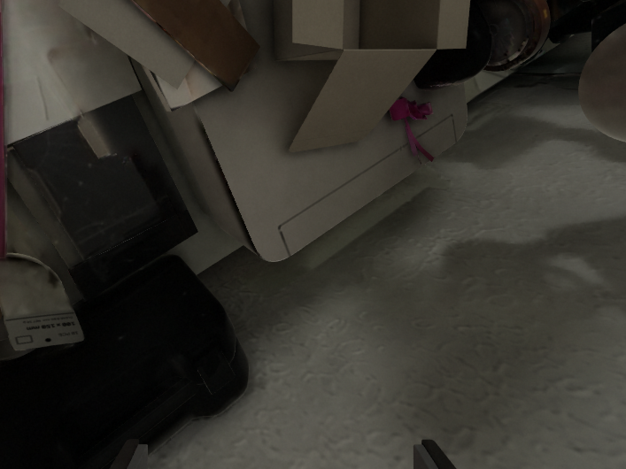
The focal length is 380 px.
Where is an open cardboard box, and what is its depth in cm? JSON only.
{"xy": [373, 26], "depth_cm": 39.7}
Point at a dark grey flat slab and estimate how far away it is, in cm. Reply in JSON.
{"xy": [88, 195], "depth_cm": 42.9}
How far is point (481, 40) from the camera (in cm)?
39.5
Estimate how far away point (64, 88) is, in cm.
39.5
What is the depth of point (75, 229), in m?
0.429
